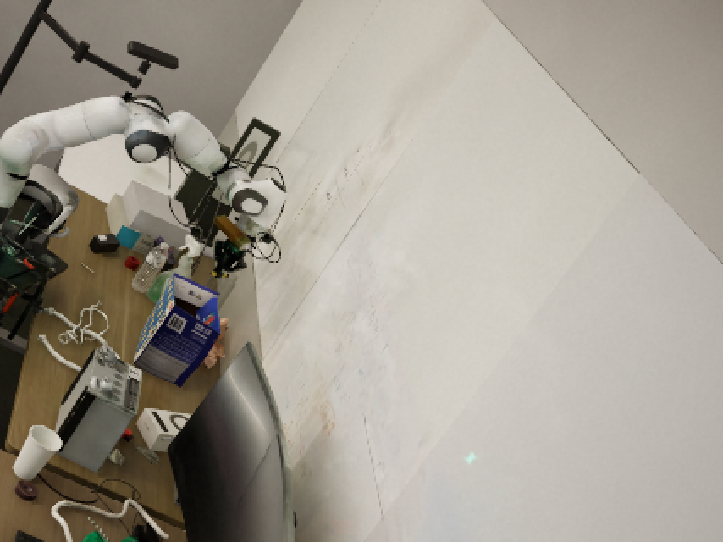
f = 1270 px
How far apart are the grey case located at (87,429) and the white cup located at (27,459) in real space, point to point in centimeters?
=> approximately 21 centimetres
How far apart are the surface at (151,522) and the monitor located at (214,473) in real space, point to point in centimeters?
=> approximately 33 centimetres
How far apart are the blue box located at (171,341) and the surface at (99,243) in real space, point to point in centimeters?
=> approximately 68 centimetres
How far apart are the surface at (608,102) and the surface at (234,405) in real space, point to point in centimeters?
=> approximately 110 centimetres
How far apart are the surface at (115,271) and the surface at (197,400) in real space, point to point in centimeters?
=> approximately 68 centimetres
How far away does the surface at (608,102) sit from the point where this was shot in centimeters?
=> approximately 260 centimetres
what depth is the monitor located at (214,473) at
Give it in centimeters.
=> approximately 289 centimetres
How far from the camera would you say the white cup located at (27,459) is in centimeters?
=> approximately 300 centimetres
